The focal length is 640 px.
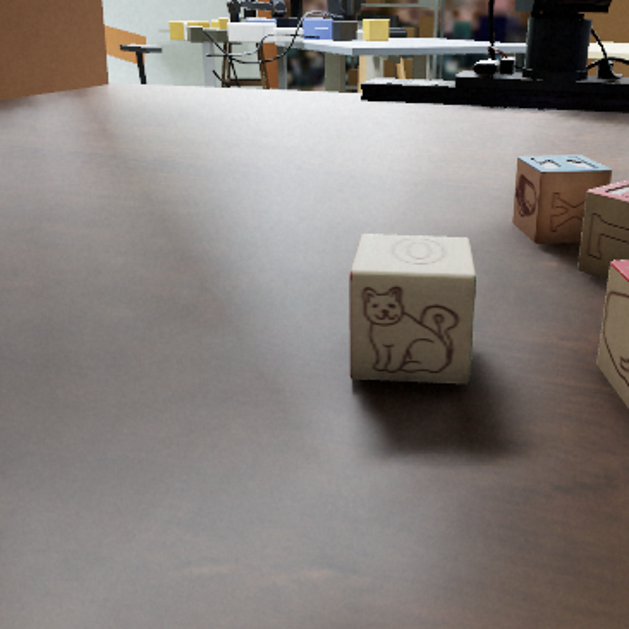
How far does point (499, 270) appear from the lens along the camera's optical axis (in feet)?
0.742

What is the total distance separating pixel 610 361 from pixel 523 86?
51.9 centimetres

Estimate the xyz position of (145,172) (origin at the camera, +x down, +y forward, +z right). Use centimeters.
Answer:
(-8.4, 37.6, -9.8)

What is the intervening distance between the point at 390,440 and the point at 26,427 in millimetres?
81

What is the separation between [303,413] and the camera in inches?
6.04

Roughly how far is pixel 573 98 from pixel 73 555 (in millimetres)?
613

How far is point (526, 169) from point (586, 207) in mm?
46

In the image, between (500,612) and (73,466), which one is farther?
(73,466)

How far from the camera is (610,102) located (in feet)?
1.898

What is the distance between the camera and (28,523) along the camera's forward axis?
12.8cm

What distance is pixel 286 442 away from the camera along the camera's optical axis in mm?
144

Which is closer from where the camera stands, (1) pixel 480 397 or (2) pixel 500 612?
(2) pixel 500 612

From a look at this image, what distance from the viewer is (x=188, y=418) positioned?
0.506 ft

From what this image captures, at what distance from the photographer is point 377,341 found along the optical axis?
0.157 m

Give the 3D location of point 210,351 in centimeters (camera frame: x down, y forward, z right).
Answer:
(0.9, 18.2, -2.8)

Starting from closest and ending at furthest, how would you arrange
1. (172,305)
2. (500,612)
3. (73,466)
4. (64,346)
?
(500,612)
(73,466)
(64,346)
(172,305)

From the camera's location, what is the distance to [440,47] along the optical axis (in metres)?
1.882

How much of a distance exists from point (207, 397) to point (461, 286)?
0.067m

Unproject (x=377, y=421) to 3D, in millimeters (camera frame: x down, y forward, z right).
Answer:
(24, 149, 15)

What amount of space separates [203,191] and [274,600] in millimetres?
257

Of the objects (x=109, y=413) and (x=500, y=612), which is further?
(x=109, y=413)

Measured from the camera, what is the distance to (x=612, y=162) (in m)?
0.381

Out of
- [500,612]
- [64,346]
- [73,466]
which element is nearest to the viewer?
[500,612]
